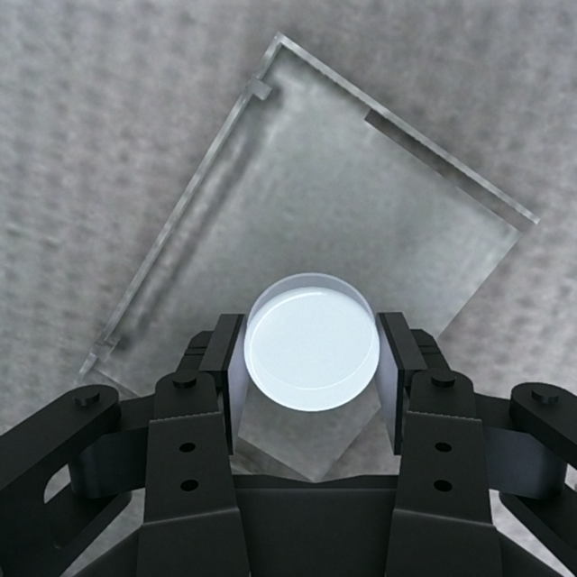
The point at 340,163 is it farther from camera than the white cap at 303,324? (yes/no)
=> yes
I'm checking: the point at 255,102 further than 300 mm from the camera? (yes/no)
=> no
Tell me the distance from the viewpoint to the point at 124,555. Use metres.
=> 0.073
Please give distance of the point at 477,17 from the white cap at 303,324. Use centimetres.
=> 10.9
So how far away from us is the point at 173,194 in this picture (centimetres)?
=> 19.2
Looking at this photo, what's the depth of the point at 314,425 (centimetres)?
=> 21.8
